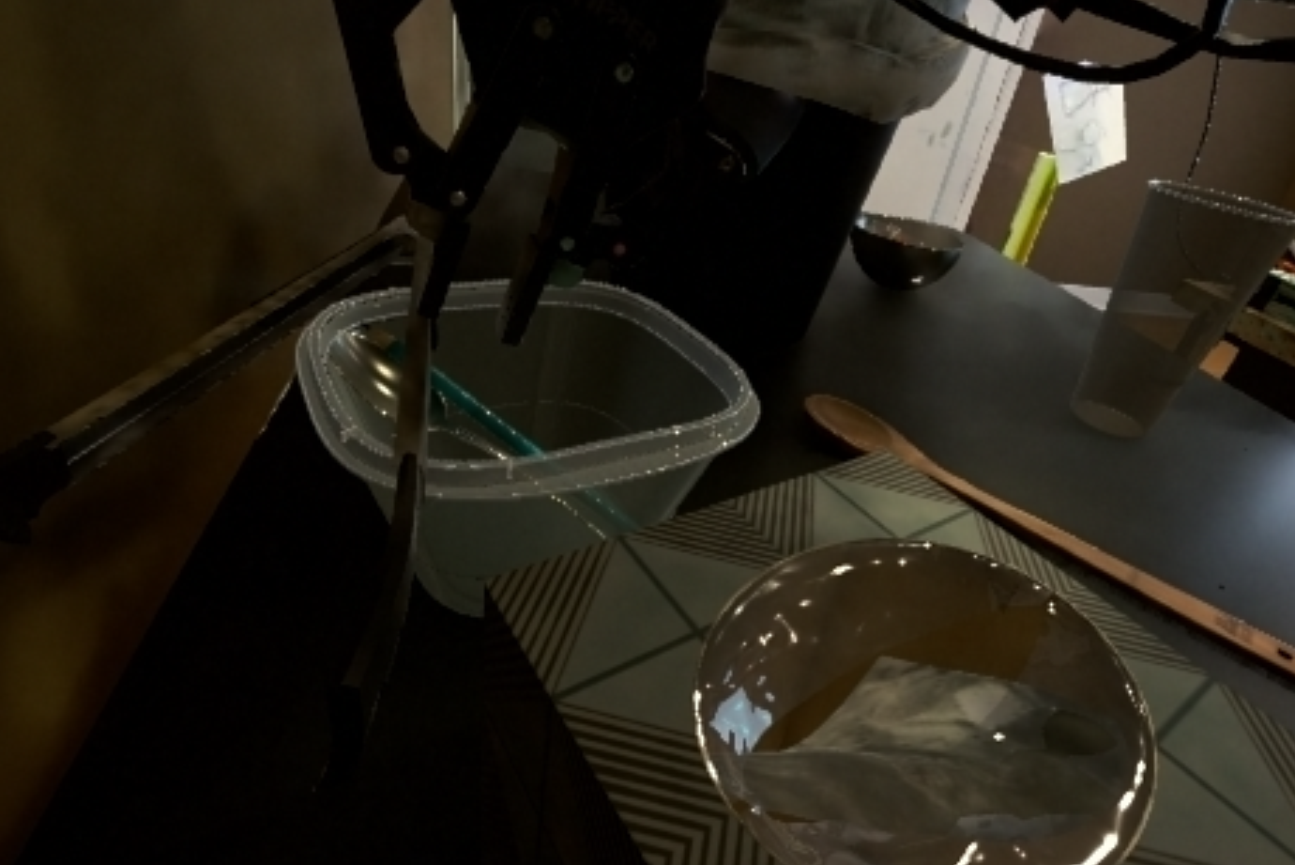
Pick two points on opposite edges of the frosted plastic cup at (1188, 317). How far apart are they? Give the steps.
Physical size ≈ 17.9 cm
Endpoints: (1147, 433), (1233, 194)
Apparent size = √((1233 - 1147)² + (433 - 194)²) = 254 px
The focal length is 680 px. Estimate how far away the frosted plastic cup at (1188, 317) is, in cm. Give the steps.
Depth = focal length × physical size / apparent size = 680 × 17.9 / 254 = 47.9 cm
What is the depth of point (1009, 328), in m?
0.706
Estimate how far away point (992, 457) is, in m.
0.462
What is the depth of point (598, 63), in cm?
21.1
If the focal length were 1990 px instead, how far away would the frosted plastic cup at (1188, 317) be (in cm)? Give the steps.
Depth = focal length × physical size / apparent size = 1990 × 17.9 / 254 = 140.2 cm
